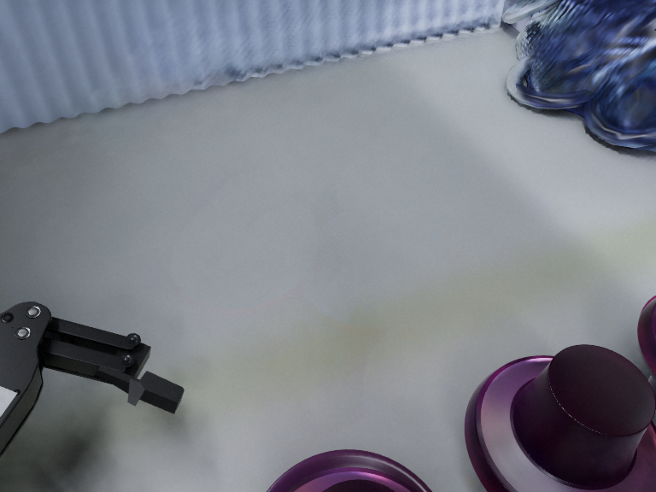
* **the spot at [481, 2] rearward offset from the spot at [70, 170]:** 14.9 cm
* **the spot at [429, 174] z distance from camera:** 42.4 cm
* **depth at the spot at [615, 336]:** 32.1 cm
